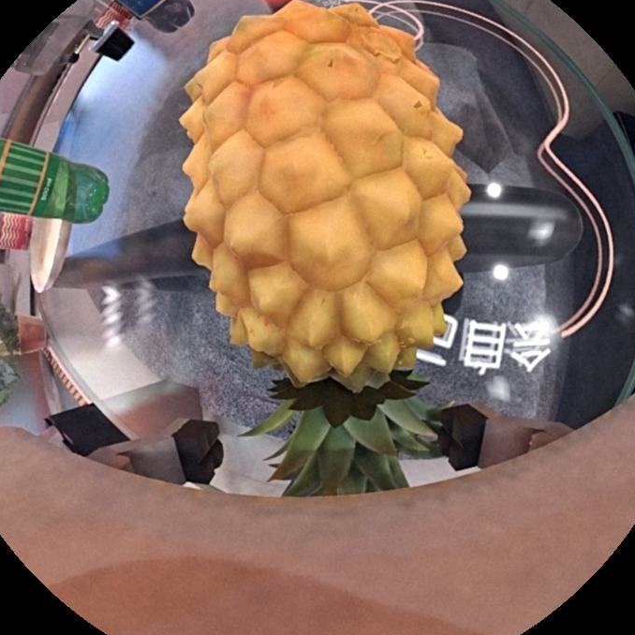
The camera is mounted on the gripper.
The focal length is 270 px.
the green soda bottle at 36,191 z distance from camera = 5 in
depth of the cream plate at 51,260 = 10 in
lens-to-potted plant at 28,328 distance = 36 in
nearer item, the pineapple at 327,92 vs the surface at 327,417 = the pineapple at 327,92
distance from camera to the surface at 293,363 = 3 in
the pineapple at 327,92 to the potted plant at 28,328 straight line = 75 in
the surface at 310,351 camera range = 3 in
